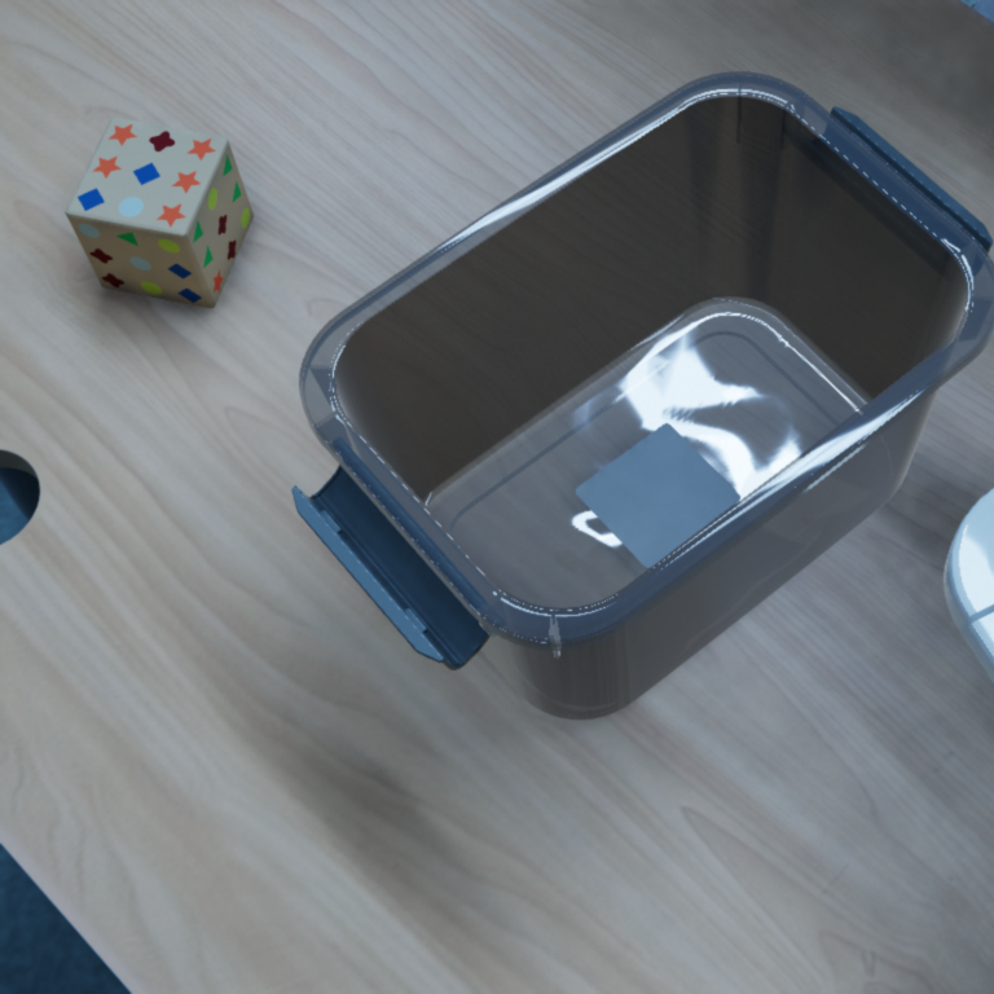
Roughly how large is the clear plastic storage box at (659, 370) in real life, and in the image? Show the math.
Real span ≈ 26.4 cm
Opposite edges: (371, 598), (918, 168)
Apparent span = sqrt((918 - 371)^2 + (598 - 168)^2) = 696 px
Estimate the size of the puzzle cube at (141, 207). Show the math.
Real span ≈ 8.3 cm
Opposite edges: (73, 194), (248, 228)
Apparent span = sqrt((248 - 73)^2 + (228 - 194)^2) = 178 px
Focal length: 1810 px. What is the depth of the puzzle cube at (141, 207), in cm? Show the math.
Depth = focal length * real span / apparent span = 1810 * 8.3 / 178 = 84.4 cm
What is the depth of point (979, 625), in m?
0.587
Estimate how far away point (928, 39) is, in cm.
90.1
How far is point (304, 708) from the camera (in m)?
0.734
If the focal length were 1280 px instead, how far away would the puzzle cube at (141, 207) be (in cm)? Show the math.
Depth = focal length * real span / apparent span = 1280 * 8.3 / 178 = 59.7 cm
